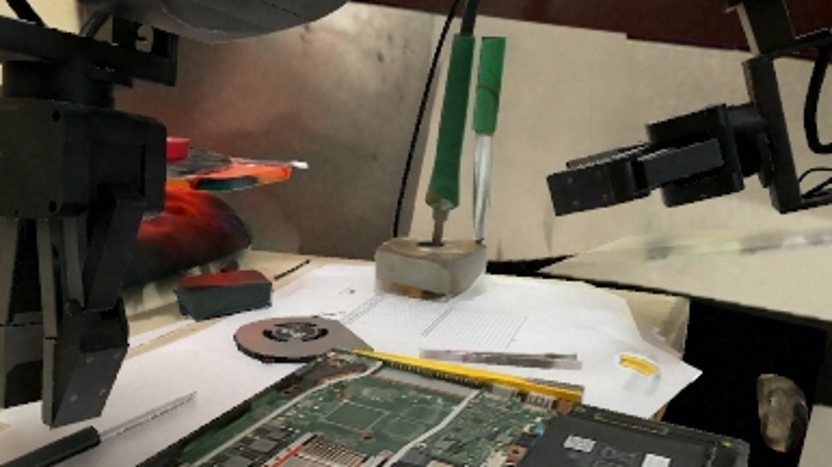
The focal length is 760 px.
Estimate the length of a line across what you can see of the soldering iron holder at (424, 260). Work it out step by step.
True size ≈ 9.7 cm
Edge pixels: (376, 270), (486, 270)
Size in the image = 486 - 376 = 110 px
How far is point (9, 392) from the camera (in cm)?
34.2
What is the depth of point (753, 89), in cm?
46.1
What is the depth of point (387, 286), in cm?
64.7
